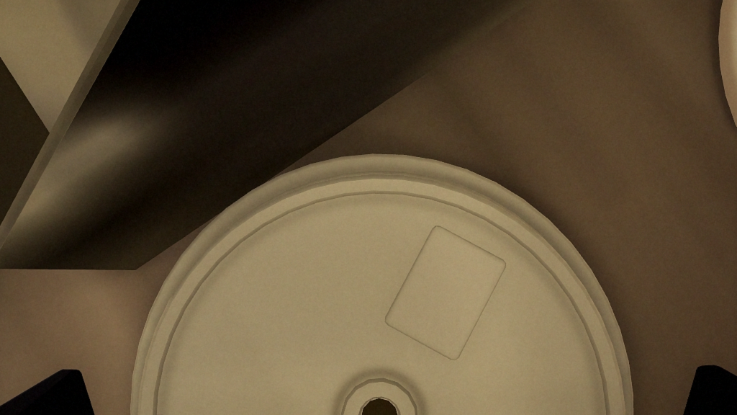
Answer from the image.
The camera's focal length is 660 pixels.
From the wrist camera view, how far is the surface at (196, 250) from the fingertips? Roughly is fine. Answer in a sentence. Measured from the fingertips, the surface at (196, 250) is 4 centimeters away.
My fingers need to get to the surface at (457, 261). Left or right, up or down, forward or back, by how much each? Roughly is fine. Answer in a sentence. My fingers reach the surface at (457, 261) once I move 1 centimeter to the right, 2 centimeters up and 1 centimeter forward.
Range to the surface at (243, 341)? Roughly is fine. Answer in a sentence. The surface at (243, 341) lies at roughly 11 centimeters from the camera.
